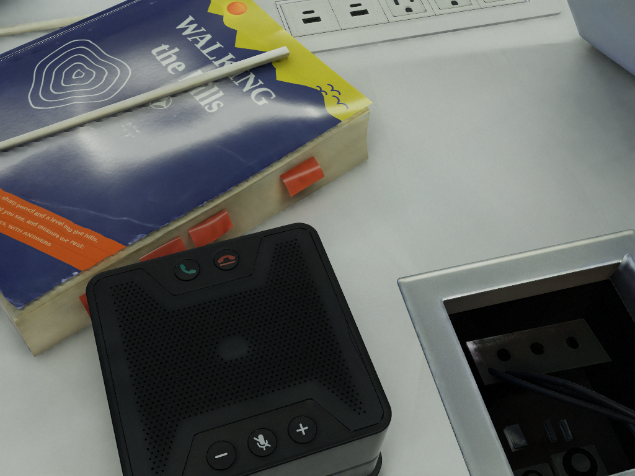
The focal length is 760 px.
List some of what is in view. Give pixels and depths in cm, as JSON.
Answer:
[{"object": "wooden stick", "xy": [35, 136], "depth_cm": 44.3}, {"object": "black cables", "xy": [586, 393], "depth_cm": 41.7}]

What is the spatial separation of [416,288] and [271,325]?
123mm

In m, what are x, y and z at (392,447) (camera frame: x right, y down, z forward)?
(0.039, 0.109, 0.396)

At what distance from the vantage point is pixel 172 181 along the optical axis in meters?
0.43

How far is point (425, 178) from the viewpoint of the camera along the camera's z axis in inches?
19.68

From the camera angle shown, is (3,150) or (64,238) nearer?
(64,238)

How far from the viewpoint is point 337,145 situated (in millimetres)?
474

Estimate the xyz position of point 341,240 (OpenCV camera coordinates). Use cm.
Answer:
(1.5, 0.1, 46.9)

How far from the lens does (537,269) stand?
0.46 metres

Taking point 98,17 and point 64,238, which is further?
point 98,17

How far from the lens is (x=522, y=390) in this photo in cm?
53.2

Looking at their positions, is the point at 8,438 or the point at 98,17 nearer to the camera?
the point at 8,438

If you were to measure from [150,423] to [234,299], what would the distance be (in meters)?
0.07

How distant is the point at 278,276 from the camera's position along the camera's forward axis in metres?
0.37

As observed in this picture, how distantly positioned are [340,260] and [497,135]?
6.03 inches

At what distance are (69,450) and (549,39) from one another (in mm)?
445

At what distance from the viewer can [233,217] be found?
45.1 cm

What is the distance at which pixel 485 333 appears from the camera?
20.00 inches
